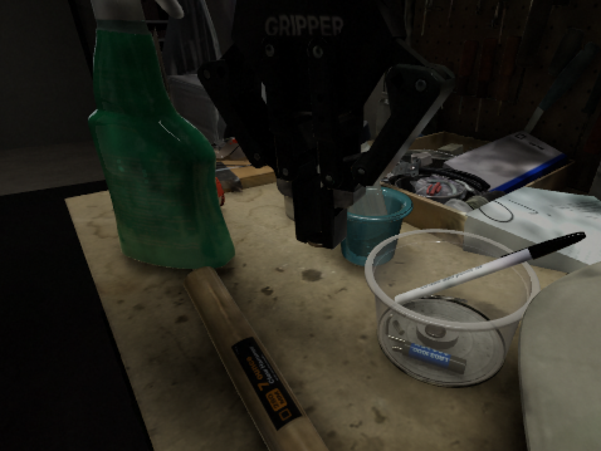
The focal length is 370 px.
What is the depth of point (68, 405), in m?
1.290
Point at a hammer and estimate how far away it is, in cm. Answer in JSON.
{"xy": [254, 369], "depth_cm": 23.3}
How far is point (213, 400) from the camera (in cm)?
23.7
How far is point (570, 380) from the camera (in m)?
0.169
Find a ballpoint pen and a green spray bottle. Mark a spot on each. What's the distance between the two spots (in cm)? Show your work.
Ballpoint pen: pixel (523, 254), depth ≈ 26.1 cm
Green spray bottle: pixel (169, 155), depth ≈ 30.6 cm
Offset across the image ≈ 28.4 cm
Depth offset = 30.6 - 26.1 = 4.5 cm
Straight-line distance = √(offset across the image² + depth offset²) = √(28.4² + 4.5²) = 28.8 cm
